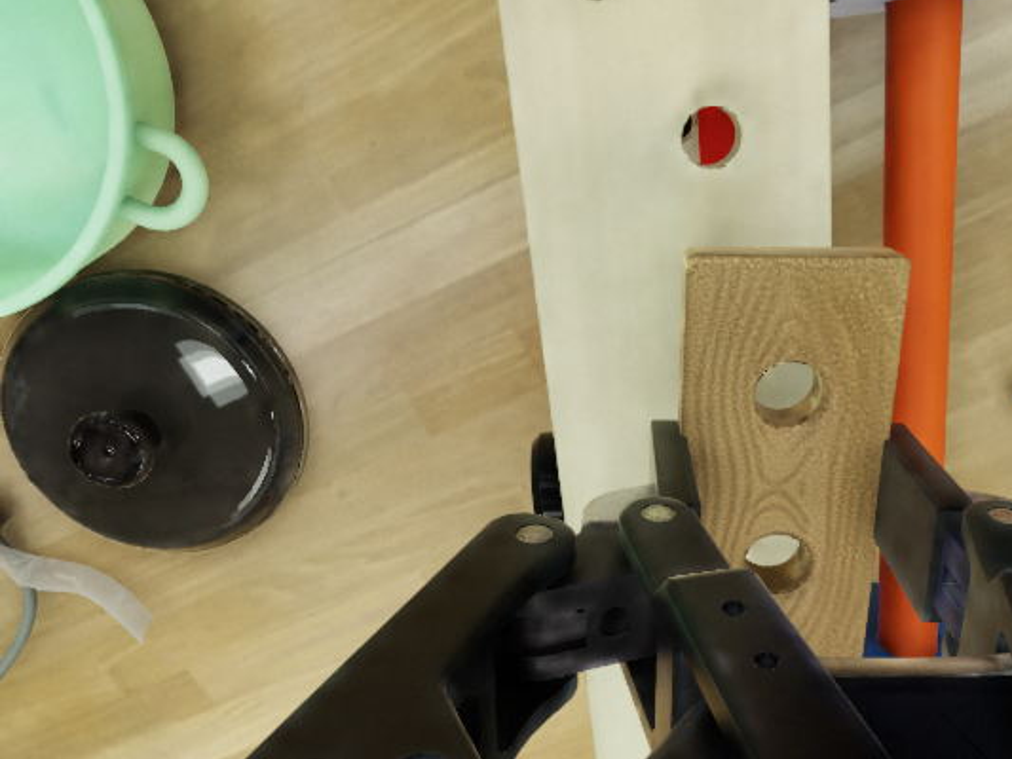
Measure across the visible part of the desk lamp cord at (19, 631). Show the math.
Real size ≈ 3.7 cm
Edges: (10, 667), (32, 588)
Size in the image = √((32 − 10)² + (667 − 588)²) = 82 px
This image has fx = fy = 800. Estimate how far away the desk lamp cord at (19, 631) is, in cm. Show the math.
Depth = focal length × real size / size in the image = 800 × 3.7 / 82 = 36.1 cm
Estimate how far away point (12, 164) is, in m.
0.296
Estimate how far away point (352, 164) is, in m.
0.298
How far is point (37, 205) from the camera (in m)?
0.301
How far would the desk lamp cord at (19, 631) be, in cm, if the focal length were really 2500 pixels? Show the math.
Depth = focal length × real size / size in the image = 2500 × 3.7 / 82 = 112.8 cm
